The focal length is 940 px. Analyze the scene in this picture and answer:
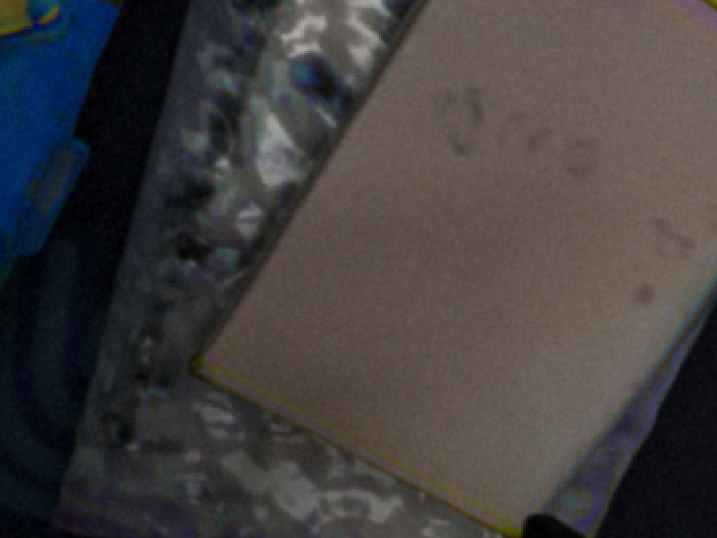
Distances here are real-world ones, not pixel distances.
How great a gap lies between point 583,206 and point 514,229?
11mm

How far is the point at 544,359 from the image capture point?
5.80 inches

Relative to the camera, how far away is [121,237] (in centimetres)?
14.8

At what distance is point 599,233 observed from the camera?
142 mm

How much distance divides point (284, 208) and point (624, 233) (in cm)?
5.1

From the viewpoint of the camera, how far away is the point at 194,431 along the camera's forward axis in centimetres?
15.0

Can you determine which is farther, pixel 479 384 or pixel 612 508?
pixel 612 508

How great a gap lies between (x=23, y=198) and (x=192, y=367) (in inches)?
1.39

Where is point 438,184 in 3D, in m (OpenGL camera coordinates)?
(0.011, 0.012, -0.137)

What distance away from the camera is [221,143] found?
13.7 centimetres

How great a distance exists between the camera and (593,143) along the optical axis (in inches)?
5.41

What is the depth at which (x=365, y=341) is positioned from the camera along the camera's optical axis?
0.143m

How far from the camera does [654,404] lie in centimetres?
16.1

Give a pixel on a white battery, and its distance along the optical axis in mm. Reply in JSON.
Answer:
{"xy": [471, 206], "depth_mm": 138}

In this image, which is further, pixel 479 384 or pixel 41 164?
pixel 479 384

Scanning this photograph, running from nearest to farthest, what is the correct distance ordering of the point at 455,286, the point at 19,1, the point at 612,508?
the point at 19,1 → the point at 455,286 → the point at 612,508

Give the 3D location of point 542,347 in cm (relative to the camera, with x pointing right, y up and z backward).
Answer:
(2.8, -1.2, -14.7)

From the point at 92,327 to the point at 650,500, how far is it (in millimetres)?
105
